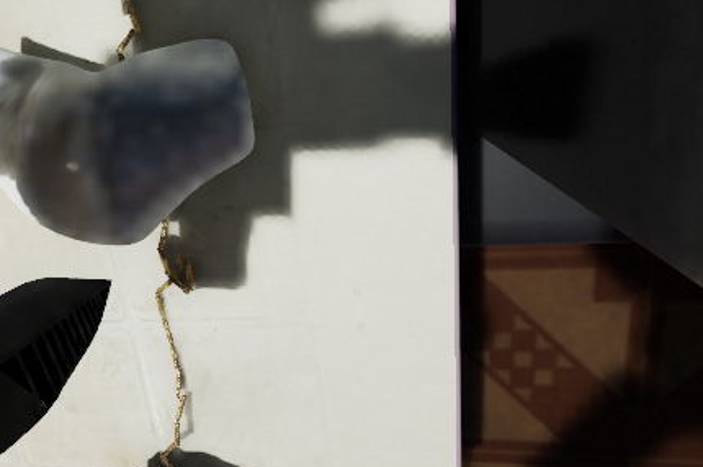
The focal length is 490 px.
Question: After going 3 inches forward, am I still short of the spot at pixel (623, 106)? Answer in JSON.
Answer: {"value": false}

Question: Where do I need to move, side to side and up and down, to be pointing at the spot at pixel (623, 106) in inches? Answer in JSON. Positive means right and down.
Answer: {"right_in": 7.9, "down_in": -0.5}

